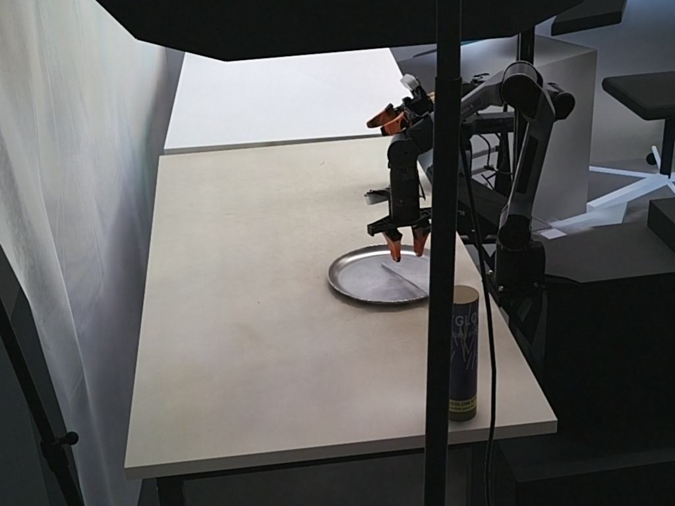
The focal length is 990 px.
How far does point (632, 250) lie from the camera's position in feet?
7.61

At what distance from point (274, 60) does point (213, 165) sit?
38.82 inches

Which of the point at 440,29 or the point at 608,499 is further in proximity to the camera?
the point at 608,499

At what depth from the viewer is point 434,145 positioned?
3.104 ft

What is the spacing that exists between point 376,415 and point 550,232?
3.179 feet

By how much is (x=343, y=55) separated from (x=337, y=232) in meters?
1.48

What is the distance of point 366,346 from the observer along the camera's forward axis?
1.82 m

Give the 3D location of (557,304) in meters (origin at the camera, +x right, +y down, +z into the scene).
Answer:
(0.490, 0.114, 2.206)

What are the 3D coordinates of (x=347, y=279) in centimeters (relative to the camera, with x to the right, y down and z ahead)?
(2.0, 5.4, 205.9)

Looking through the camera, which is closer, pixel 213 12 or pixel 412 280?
pixel 213 12

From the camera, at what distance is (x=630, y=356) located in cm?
230.1

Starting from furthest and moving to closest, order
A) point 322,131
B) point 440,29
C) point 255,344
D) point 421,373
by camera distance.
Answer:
1. point 322,131
2. point 255,344
3. point 421,373
4. point 440,29

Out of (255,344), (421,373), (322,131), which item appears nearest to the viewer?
(421,373)

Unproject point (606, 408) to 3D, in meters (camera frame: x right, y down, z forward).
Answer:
(0.641, 0.371, 2.358)

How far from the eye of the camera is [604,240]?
2.37m

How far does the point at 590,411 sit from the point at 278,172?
1.00m

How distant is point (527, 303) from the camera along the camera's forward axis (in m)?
2.34

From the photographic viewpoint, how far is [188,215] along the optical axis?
7.847 feet

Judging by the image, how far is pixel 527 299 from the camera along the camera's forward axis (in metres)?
2.35

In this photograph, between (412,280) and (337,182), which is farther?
(337,182)

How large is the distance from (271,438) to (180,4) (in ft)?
2.54

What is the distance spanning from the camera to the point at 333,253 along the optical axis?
2.17 meters

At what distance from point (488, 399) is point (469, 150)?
36.89 inches
